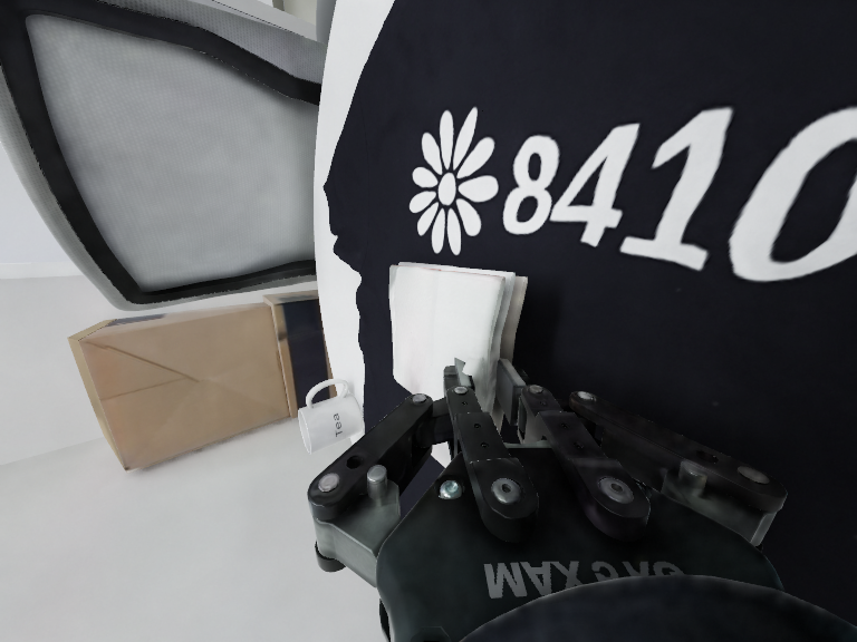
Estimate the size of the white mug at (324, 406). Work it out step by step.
Real size ≈ 11.1 cm
Edges: (315, 385), (339, 442)
Apparent size = √((339 - 315)² + (442 - 385)²) = 62 px
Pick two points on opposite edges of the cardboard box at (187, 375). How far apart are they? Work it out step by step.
Real size ≈ 55.5 cm
Edges: (165, 313), (211, 444)
Apparent size = √((211 - 165)² + (444 - 313)²) = 139 px
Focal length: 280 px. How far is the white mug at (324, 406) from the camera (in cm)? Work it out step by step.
Distance = focal length × real size / apparent size = 280 × 11.1 / 62 = 50.1 cm
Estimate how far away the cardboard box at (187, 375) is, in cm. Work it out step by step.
Distance = focal length × real size / apparent size = 280 × 55.5 / 139 = 111.8 cm
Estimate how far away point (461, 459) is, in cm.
8.6
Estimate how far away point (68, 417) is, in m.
1.143
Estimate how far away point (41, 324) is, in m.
1.051
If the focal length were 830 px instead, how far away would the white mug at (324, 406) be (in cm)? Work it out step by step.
Distance = focal length × real size / apparent size = 830 × 11.1 / 62 = 148.6 cm
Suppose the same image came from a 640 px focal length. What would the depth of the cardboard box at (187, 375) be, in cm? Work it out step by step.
Distance = focal length × real size / apparent size = 640 × 55.5 / 139 = 255.5 cm
